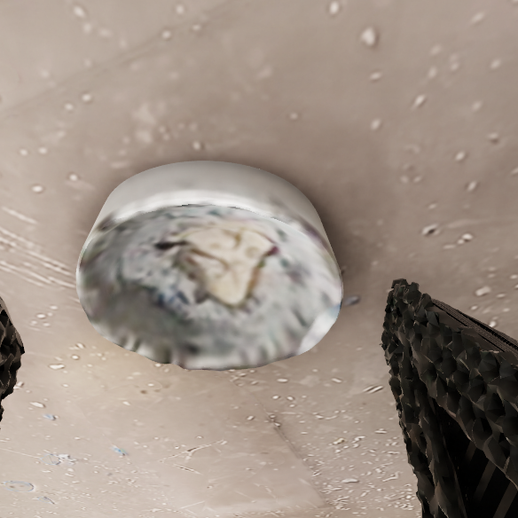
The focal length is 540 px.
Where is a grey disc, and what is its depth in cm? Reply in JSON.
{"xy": [178, 251], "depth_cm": 11.2}
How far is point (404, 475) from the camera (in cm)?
19.2
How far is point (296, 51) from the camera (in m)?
0.082
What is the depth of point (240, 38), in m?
0.081
